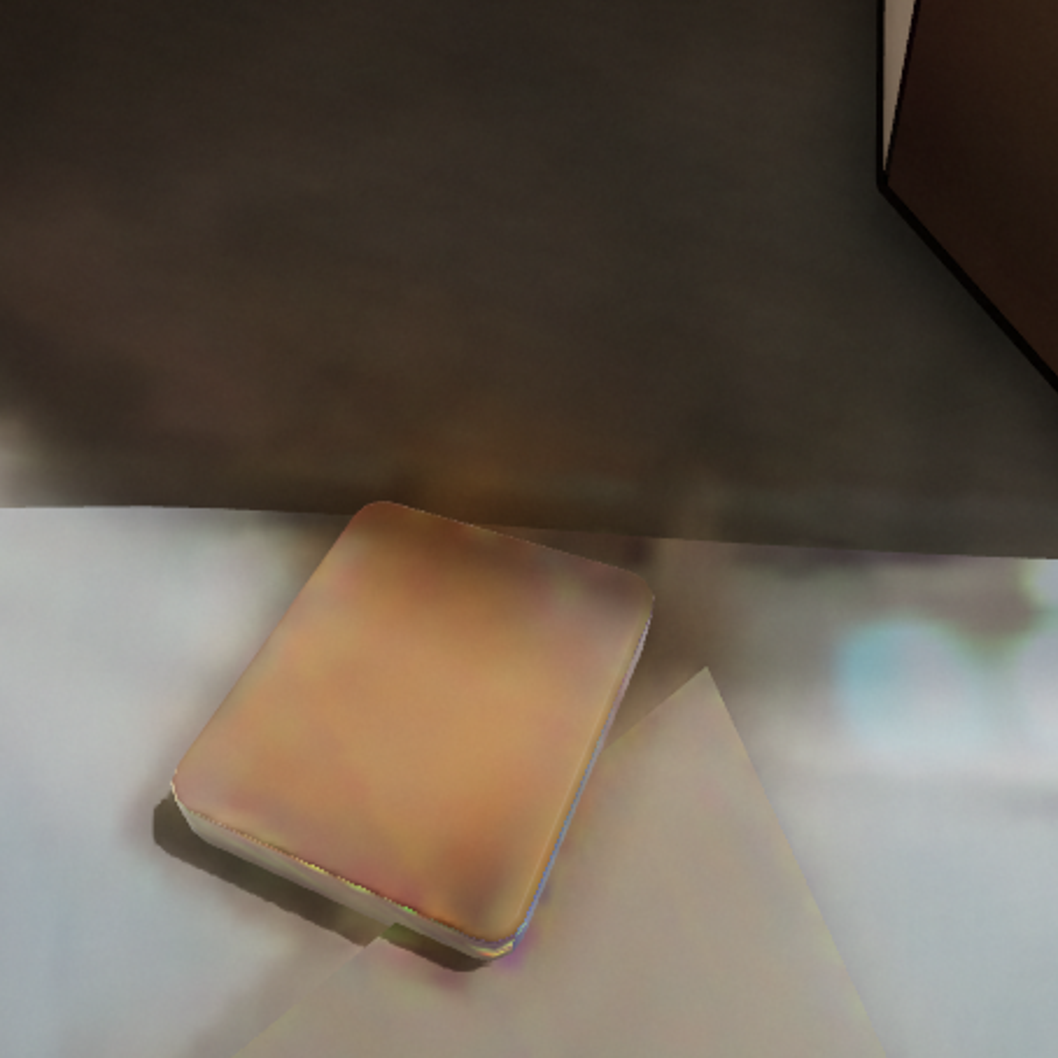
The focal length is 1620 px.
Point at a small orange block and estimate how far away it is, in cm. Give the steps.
Location: (395, 751)
Opposite edges: (330, 899), (484, 529)
Size in pixels = √((484 - 330)² + (899 - 529)²) = 401 px
Real size ≈ 3.5 cm
Distance from the camera = focal length · real size / size in pixels = 1620 · 3.5 / 401 = 14.1 cm
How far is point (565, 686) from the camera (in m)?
0.142
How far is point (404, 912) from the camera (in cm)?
13.5
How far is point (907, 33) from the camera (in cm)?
17.6
